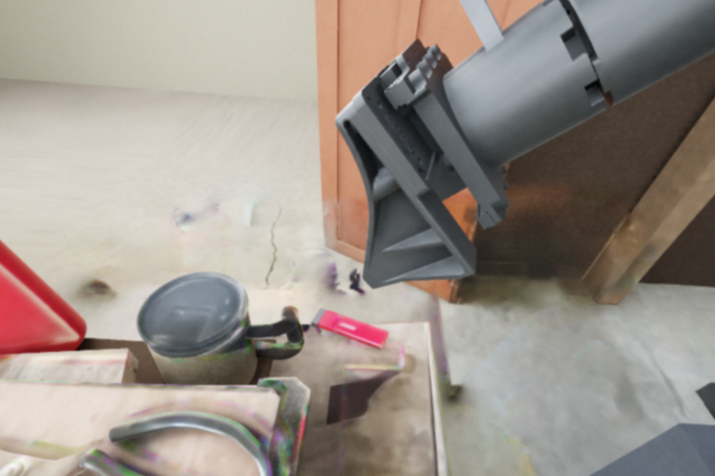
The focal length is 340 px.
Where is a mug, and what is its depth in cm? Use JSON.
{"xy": [211, 367], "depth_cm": 31.2}
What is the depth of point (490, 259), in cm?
132.9
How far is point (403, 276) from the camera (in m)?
0.211
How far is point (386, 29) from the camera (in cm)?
83.0
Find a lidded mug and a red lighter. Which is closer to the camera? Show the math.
Lidded mug: at (189, 316), depth ~ 31.2 cm
Red lighter: at (340, 327), depth ~ 43.6 cm
Depths: 31.2 < 43.6
Closer to the camera: lidded mug
